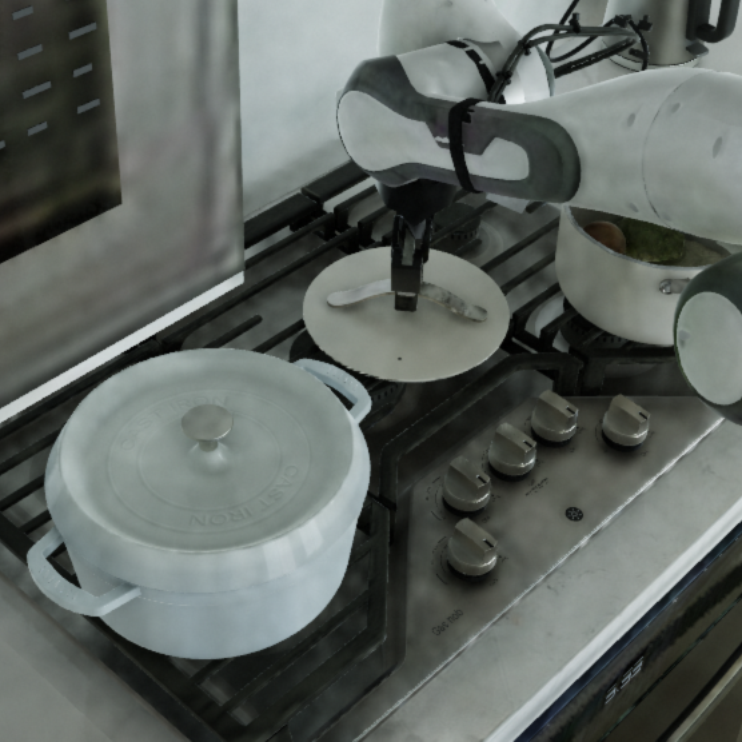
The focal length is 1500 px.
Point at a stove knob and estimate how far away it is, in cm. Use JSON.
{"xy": [473, 546], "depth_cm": 124.6}
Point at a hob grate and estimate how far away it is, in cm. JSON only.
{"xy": [280, 715], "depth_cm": 110.2}
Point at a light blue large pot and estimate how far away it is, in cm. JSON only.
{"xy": [115, 603], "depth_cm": 104.8}
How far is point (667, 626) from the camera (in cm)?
141.0
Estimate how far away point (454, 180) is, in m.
1.10
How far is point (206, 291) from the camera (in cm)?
73.1
